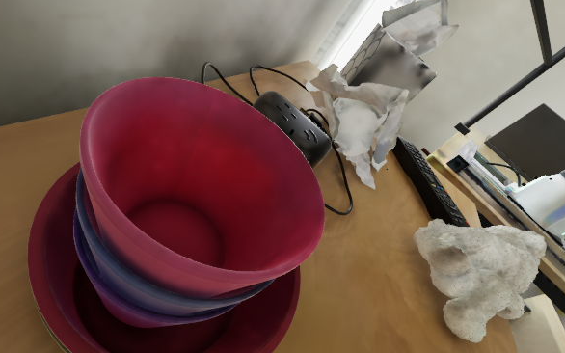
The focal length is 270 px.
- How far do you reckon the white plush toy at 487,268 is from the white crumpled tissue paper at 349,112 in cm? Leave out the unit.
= 23.1
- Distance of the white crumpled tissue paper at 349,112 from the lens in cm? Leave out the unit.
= 36.3
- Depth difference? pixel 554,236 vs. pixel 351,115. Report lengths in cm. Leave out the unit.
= 43.2
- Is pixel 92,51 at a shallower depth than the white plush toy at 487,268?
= yes
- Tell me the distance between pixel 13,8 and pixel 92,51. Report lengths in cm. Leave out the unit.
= 6.3
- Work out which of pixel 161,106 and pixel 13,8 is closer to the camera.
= pixel 161,106
